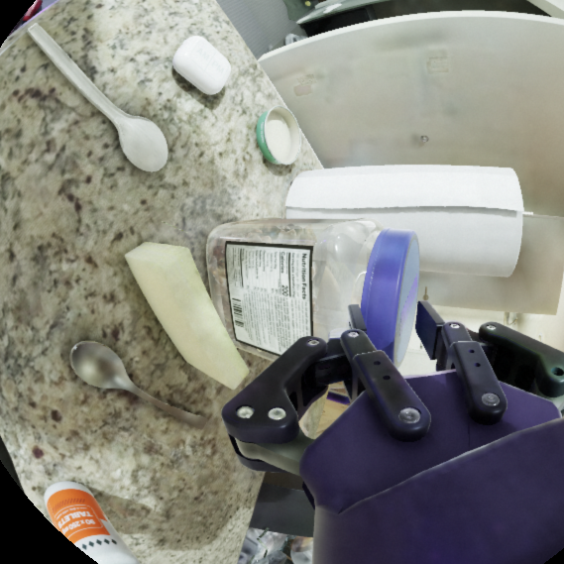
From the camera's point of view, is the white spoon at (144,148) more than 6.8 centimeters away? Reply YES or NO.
YES
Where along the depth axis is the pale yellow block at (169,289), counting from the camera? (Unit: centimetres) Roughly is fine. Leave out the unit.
15
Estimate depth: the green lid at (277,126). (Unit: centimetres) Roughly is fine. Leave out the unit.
29
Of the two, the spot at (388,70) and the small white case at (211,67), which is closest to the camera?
small white case at (211,67)
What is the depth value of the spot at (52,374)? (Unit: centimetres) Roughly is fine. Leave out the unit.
13
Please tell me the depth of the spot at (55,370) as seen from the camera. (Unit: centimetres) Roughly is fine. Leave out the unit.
13
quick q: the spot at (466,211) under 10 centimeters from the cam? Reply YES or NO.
NO
